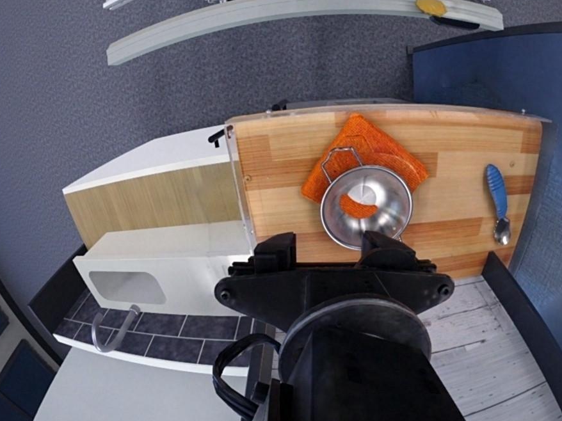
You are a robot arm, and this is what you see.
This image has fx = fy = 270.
Query: Please estimate how far the silver wok style pan at (x=392, y=214) lies ahead of the gripper tips along its pointing axis.
(1) 268 millimetres (2) 588 millimetres (3) 122 millimetres
Result: (3) 122 millimetres
Query: Does the spoon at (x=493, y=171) lie left or right of the jaws?
(1) right (2) left
Result: (1) right
Query: distance left right from fingers to the silver wok style pan at (x=392, y=214)?
(1) 81 millimetres right (2) 81 millimetres left
Result: (1) 81 millimetres right
Query: What left/right and up/down correction puts the point at (x=388, y=152) dead ahead of the jaws?
(1) 71 millimetres right; 70 millimetres down (2) 71 millimetres right; 70 millimetres up (3) 71 millimetres left; 70 millimetres up (4) 71 millimetres left; 70 millimetres down
Result: (2) 71 millimetres right; 70 millimetres up
Query: Sideways, where's the point at (x=109, y=0) compared to the fingertips?
(1) 242 millimetres left (2) 242 millimetres right
Result: (1) 242 millimetres left
Query: Moving forward 73 millimetres along where it's aimed, does the hand stay short of the spoon?
(1) Yes (2) No
Result: (1) Yes
Query: To get the tool pointing straight at the point at (x=292, y=124), which way do I go and by how much?
(1) 28 millimetres left; 97 millimetres up (2) 28 millimetres left; 97 millimetres down (3) 28 millimetres right; 97 millimetres up (4) 28 millimetres right; 97 millimetres down
Result: (1) 28 millimetres left; 97 millimetres up
